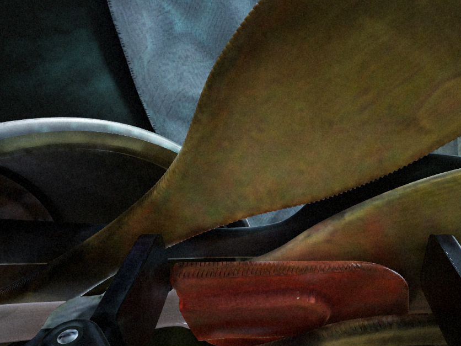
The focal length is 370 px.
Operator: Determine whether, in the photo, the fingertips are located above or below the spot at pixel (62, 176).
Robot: Below.
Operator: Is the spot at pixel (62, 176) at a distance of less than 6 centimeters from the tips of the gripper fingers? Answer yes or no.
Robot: No.
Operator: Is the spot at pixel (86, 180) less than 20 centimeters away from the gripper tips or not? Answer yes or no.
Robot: Yes.
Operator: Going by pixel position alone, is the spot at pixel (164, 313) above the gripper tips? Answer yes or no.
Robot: No.
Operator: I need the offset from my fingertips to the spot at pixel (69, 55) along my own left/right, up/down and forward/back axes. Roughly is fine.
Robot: 14 centimeters left; 4 centimeters up; 14 centimeters forward.
